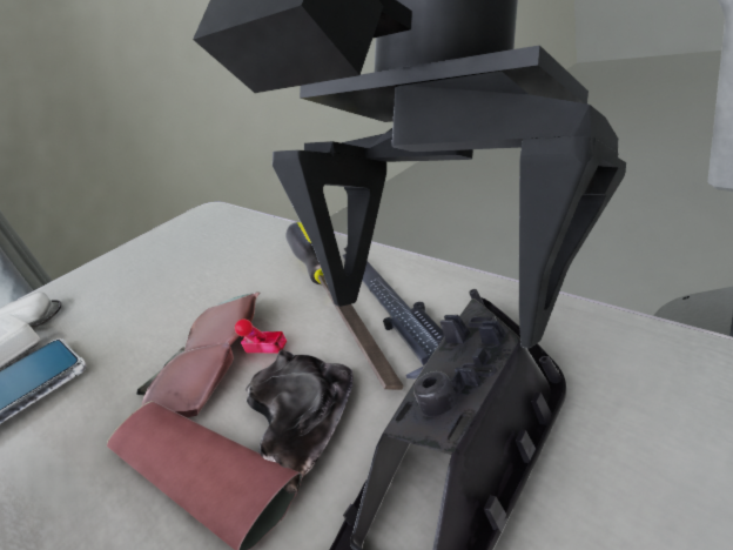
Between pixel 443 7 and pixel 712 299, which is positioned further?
pixel 712 299

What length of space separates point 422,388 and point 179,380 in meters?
0.21

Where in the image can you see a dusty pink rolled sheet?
(236, 482)

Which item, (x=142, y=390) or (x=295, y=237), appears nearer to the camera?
(x=142, y=390)

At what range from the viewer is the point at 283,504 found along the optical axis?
0.836 ft

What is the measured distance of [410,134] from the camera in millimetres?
170

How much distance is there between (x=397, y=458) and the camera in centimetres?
25.5

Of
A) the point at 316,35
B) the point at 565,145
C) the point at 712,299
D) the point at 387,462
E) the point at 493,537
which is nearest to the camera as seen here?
the point at 316,35

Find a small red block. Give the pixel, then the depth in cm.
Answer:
[254, 337], 36.6 cm

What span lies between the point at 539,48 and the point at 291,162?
108 mm

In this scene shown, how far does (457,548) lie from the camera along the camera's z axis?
0.661 feet

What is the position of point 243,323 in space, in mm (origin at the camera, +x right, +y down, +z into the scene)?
(-94, 37, 359)

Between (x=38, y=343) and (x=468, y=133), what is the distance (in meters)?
0.51

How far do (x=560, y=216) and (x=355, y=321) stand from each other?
23.0cm

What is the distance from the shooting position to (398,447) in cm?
25.5

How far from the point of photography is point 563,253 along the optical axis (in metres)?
0.18

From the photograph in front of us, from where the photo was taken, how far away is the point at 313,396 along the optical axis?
12.01 inches

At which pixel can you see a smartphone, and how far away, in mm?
(5,393), 401 mm

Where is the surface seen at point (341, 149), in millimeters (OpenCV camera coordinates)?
(-12, -60, 222)

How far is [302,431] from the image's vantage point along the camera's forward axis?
0.29m
